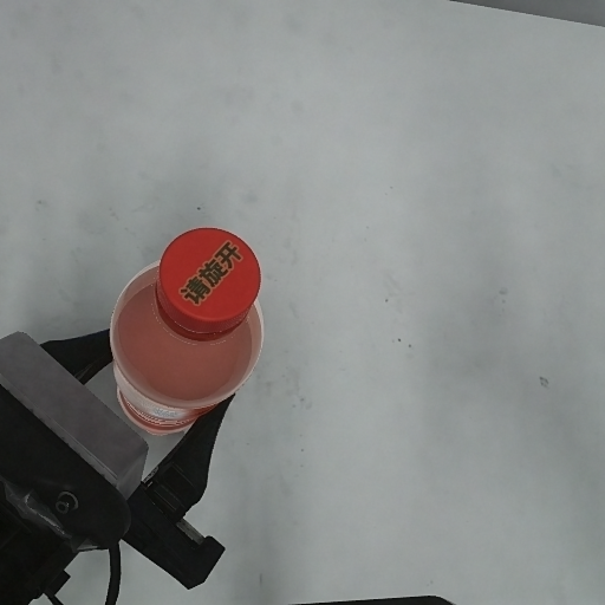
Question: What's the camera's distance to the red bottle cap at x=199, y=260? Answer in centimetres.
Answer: about 15.6cm

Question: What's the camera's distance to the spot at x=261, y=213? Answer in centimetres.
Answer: about 46.5cm

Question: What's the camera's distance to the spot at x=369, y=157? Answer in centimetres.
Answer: about 50.5cm

